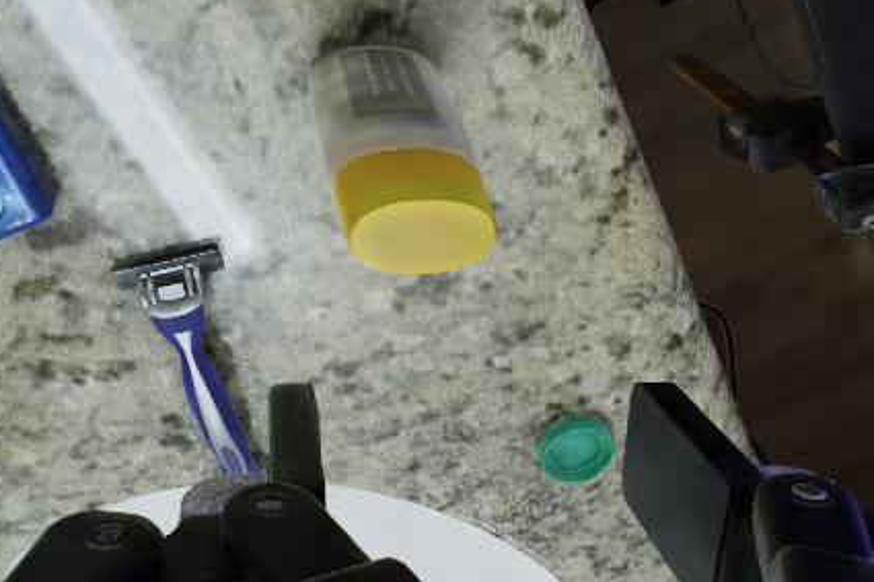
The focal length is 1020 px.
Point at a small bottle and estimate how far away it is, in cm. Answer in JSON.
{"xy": [408, 93], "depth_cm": 28.7}
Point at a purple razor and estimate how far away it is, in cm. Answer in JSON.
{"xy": [198, 385], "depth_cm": 37.1}
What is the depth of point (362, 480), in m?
0.43
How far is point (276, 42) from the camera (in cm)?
32.5
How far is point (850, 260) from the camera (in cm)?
142.2
